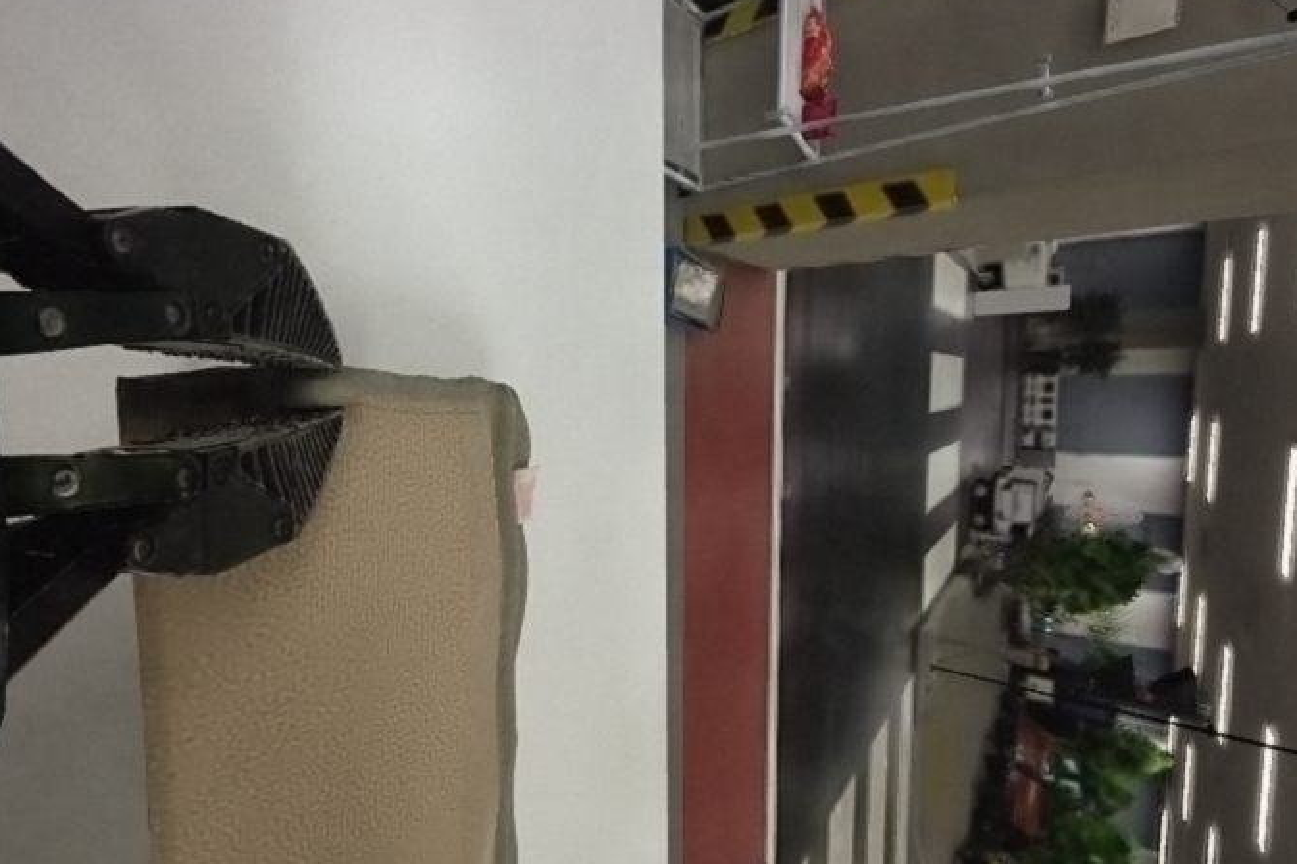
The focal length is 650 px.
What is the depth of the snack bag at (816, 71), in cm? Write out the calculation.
True size ~ 20.8 cm
Opposite edges: (813, 101), (822, 19)
Size in the image = sqrt((822 - 813)**2 + (101 - 19)**2) = 82 px
Distance = focal length * true size / size in the image = 650 * 20.8 / 82 = 164.9 cm
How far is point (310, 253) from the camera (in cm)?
31.5
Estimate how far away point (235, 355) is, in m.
0.16
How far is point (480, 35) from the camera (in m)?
0.39
